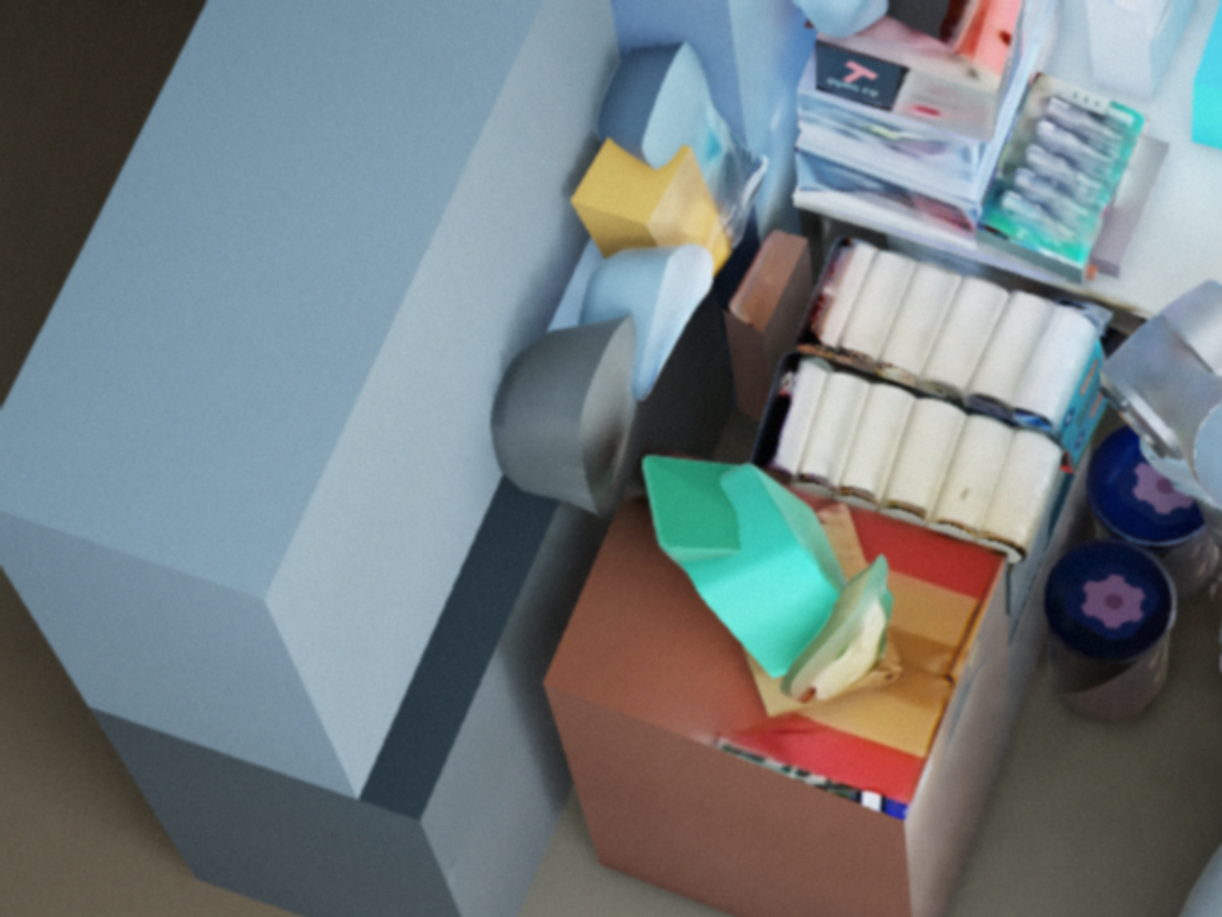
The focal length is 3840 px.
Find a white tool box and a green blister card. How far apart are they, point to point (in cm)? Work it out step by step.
White tool box: at (906, 133), depth ≈ 294.5 cm
Green blister card: at (1065, 131), depth ≈ 302.8 cm
Offset across the image ≈ 12.5 cm
Depth offset = 302.8 − 294.5 = 8.3 cm
Straight-line distance = √(offset across the image² + depth offset²) = √(12.5² + 8.3²) = 15.0 cm
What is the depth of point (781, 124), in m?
3.038
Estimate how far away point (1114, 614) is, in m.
3.161
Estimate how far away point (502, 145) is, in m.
2.673
